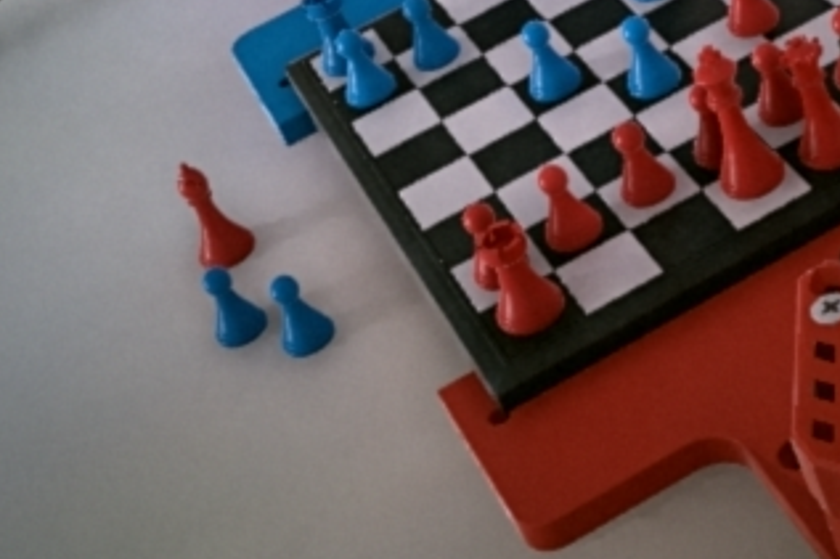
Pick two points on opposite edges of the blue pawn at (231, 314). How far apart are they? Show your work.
Actual span ≈ 2.1 cm
Opposite edges: (201, 283), (254, 339)
Span in pixels = √((254 − 201)² + (339 − 283)²) = 77 px
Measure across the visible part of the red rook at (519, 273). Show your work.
Actual span ≈ 2.8 cm
Opposite edges: (502, 222), (538, 330)
Span in pixels = √((538 − 502)² + (330 − 222)²) = 114 px
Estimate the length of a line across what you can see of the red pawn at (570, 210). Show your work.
Actual span ≈ 2.2 cm
Opposite edges: (564, 167), (576, 248)
Span in pixels = √((576 − 564)² + (248 − 167)²) = 82 px
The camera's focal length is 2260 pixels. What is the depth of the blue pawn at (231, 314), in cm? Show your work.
Depth = focal length × actual span ÷ span in pixels = 2260 × 2.1 ÷ 77 = 61.6 cm
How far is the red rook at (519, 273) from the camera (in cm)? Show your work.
Depth = focal length × actual span ÷ span in pixels = 2260 × 2.8 ÷ 114 = 55.5 cm
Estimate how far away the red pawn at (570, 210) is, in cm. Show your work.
Depth = focal length × actual span ÷ span in pixels = 2260 × 2.2 ÷ 82 = 60.6 cm
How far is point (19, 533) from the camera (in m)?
0.578
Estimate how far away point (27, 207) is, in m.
0.706
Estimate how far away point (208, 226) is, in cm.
64.4
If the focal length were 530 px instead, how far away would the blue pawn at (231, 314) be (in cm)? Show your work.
Depth = focal length × actual span ÷ span in pixels = 530 × 2.1 ÷ 77 = 14.5 cm
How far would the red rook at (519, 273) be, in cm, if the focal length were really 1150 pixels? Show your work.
Depth = focal length × actual span ÷ span in pixels = 1150 × 2.8 ÷ 114 = 28.2 cm
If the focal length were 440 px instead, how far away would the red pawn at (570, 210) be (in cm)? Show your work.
Depth = focal length × actual span ÷ span in pixels = 440 × 2.2 ÷ 82 = 11.8 cm
